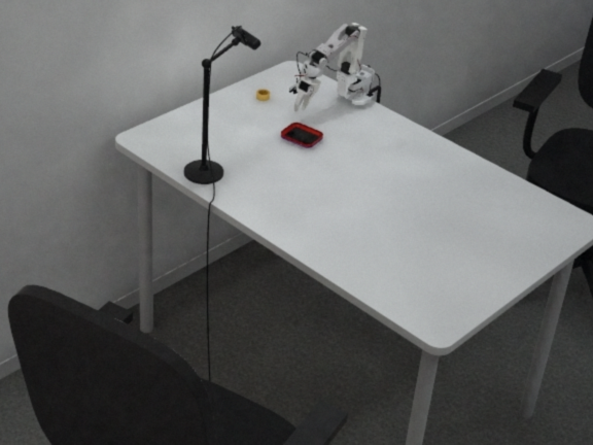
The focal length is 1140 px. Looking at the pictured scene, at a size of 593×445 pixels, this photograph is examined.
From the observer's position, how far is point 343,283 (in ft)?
9.177

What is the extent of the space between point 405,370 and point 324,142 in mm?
803

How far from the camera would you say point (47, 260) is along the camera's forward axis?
337.5 centimetres

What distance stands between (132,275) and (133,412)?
1553mm

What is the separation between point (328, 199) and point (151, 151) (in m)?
0.527

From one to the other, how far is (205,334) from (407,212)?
94.2 cm

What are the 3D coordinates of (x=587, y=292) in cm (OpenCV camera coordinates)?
(101.7, 24.3, 399.3)

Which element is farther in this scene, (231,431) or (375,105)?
(375,105)

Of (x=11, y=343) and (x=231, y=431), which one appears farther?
(x=11, y=343)

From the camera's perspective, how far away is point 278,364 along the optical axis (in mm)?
3594

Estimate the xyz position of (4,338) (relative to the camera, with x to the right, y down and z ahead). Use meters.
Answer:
(-0.865, 0.343, 3.395)

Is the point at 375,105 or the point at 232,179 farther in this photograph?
the point at 375,105

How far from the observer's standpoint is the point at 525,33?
4900 millimetres

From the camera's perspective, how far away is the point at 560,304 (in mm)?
3217

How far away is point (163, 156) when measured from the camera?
10.487ft

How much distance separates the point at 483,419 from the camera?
11.349 ft

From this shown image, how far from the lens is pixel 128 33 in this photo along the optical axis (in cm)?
318.9
